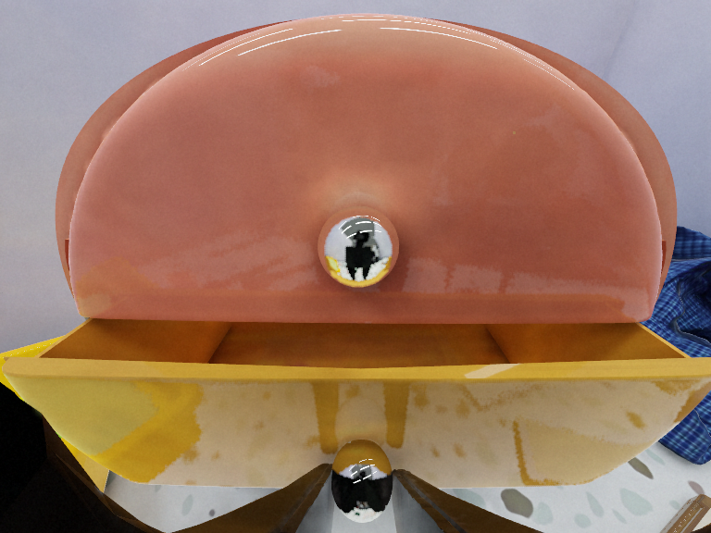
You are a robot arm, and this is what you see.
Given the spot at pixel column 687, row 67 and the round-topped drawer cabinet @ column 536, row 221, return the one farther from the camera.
The spot at pixel column 687, row 67
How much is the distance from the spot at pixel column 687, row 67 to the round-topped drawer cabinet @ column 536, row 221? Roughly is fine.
Approximately 57 cm
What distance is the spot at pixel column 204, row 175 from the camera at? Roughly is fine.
Approximately 6 cm
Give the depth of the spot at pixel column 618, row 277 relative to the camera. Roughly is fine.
Approximately 7 cm
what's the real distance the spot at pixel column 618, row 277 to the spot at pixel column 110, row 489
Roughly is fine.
Approximately 33 cm
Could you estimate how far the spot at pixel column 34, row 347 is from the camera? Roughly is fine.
Approximately 21 cm
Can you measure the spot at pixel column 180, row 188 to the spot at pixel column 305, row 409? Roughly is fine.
Approximately 7 cm
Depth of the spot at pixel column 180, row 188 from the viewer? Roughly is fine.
Approximately 6 cm
